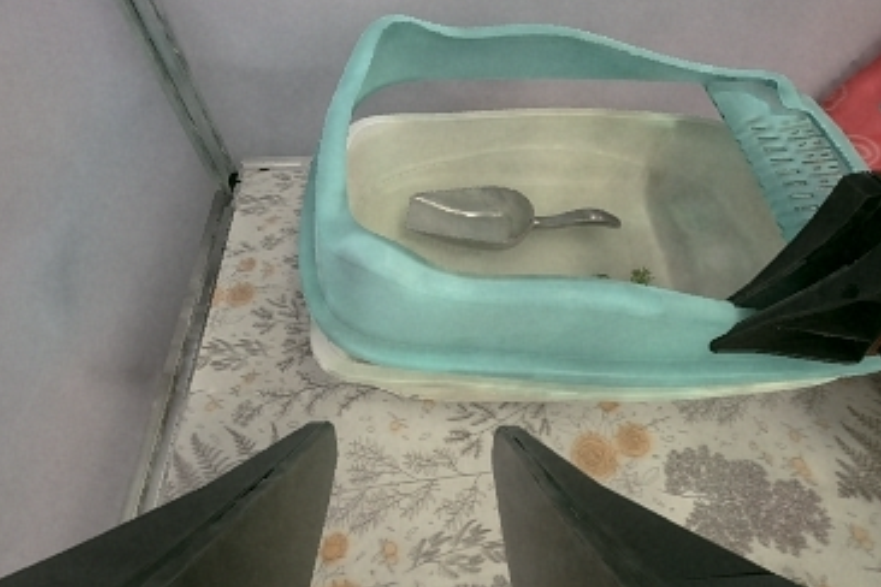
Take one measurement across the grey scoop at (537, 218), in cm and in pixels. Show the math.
True span: about 23.2 cm
Edge pixels: (407, 218), (620, 218)
Span in the image = 620 - 407 = 213 px
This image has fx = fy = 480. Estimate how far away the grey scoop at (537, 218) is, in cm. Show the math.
Distance = focal length * true span / span in the image = 480 * 23.2 / 213 = 52.3 cm
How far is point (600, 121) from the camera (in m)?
0.546
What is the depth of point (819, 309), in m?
0.268
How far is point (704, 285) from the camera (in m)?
0.522
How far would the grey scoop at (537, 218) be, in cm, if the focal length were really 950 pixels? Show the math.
Distance = focal length * true span / span in the image = 950 * 23.2 / 213 = 103.5 cm
